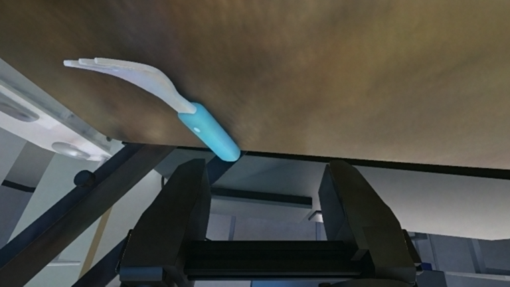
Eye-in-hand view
**Question:** What's the straight-line gap from fingertip to the fork?
**Answer:** 66 mm

**Question:** From where this photo was taken, how far away is the spot at (421, 85)?
**Answer:** 90 mm

**Question:** Estimate the distance between the fingertips and the spot at (210, 50).
**Answer:** 57 mm

**Question:** What's the camera's distance to the spot at (250, 86)?
**Answer:** 101 mm

**Question:** Need to know: does aligning with the spot at (421, 85) require a leftward move of the jaws? Return a boolean.
**Answer:** false

